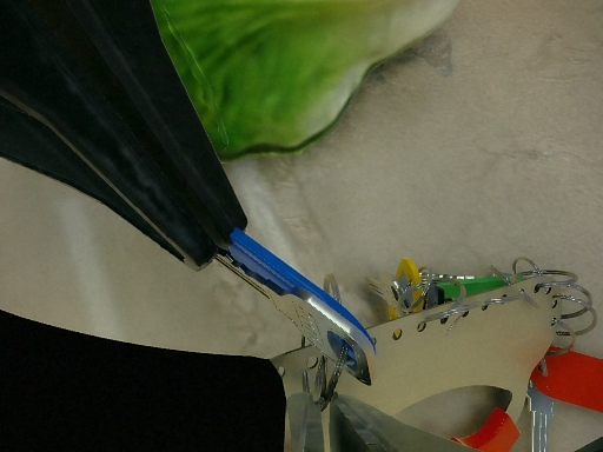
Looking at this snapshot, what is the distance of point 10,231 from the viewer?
0.236m

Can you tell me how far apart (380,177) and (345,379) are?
0.137 meters

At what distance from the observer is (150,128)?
7.6cm

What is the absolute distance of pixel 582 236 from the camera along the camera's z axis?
229 mm

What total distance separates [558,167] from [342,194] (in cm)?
11.5

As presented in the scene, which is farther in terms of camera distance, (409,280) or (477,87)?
(477,87)

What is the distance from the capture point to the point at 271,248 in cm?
22.9

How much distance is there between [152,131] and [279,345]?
0.152 metres

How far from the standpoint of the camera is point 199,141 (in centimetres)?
8.2

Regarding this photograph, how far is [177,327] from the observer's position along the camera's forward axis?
0.215 meters

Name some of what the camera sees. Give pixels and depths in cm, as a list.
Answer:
- grey keyring (492, 350): 16.6 cm

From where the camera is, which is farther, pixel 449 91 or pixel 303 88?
pixel 449 91

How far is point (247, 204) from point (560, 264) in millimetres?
155

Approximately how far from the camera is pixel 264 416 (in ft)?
0.070

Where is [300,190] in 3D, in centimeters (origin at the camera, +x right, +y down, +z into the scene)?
(0.0, -1.9, 24.1)

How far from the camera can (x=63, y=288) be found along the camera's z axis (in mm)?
223

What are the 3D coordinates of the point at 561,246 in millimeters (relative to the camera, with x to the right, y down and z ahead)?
(126, 10, 227)

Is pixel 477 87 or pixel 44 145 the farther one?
pixel 477 87
